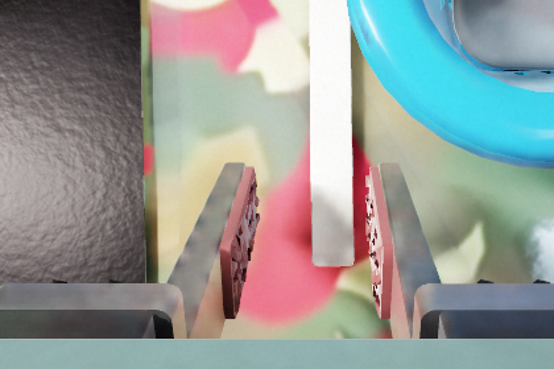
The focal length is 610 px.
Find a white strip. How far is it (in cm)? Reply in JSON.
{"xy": [337, 139], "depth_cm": 17.2}
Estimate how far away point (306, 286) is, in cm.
17.1
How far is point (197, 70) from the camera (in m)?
0.18
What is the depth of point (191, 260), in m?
0.11
